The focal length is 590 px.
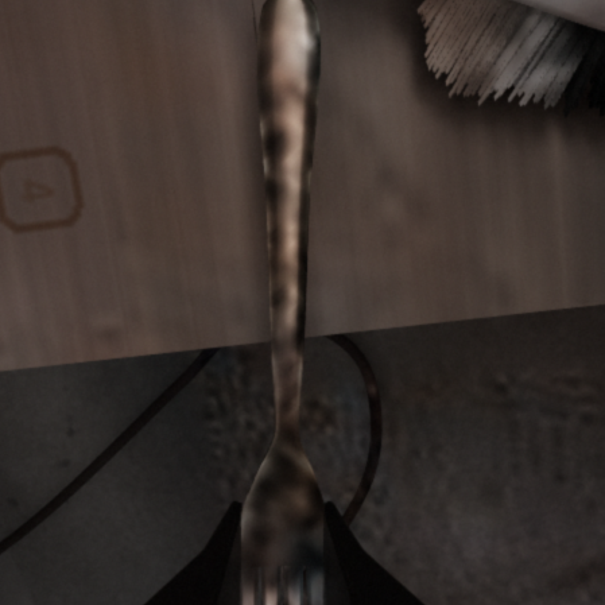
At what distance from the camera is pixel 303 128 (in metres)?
0.155

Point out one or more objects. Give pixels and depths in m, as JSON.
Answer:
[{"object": "metal utensil", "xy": [286, 107], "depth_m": 0.155}, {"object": "white dish brush", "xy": [500, 4], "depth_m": 0.164}]

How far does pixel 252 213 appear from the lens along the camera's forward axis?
0.194 m

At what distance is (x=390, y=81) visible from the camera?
7.43 inches

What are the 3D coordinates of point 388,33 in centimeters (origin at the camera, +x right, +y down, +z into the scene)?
(2.7, -8.5, 18.6)

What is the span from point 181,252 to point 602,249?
5.48 inches

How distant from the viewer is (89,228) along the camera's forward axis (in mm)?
192

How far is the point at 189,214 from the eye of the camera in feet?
0.633

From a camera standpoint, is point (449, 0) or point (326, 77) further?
point (326, 77)

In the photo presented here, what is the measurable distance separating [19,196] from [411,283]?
0.433 ft

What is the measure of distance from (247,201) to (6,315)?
0.295ft

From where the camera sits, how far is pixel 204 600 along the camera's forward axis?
12.0 cm

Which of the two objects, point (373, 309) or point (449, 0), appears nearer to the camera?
point (449, 0)

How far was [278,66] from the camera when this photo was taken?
0.504 feet

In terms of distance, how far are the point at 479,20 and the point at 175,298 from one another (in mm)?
124

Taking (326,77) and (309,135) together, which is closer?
(309,135)

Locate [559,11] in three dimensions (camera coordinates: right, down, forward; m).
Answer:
(0.068, -0.077, 0.159)

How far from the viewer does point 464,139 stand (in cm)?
19.3
